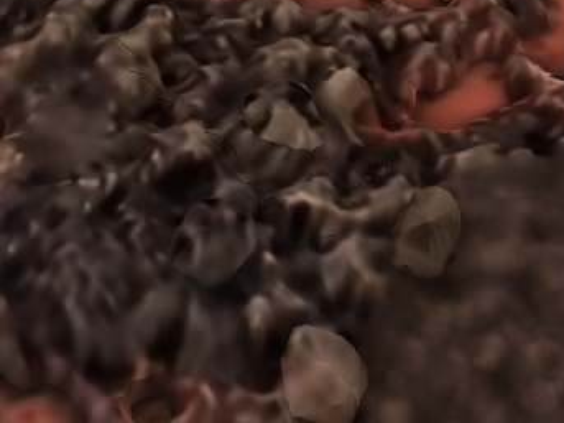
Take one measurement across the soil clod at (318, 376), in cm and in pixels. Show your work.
True size ≈ 1.8 cm
Edges: (283, 365), (364, 390)
Size in the image = sqrt((364 - 283)^2 + (390 - 365)^2) = 85 px
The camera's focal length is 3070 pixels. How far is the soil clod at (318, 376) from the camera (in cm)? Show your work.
Distance from the camera = focal length * true size / size in the image = 3070 * 1.8 / 85 = 65.0 cm
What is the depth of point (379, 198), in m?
0.65
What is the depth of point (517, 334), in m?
0.63
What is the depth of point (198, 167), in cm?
64.8
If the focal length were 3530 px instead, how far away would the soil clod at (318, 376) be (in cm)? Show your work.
Distance from the camera = focal length * true size / size in the image = 3530 * 1.8 / 85 = 74.8 cm
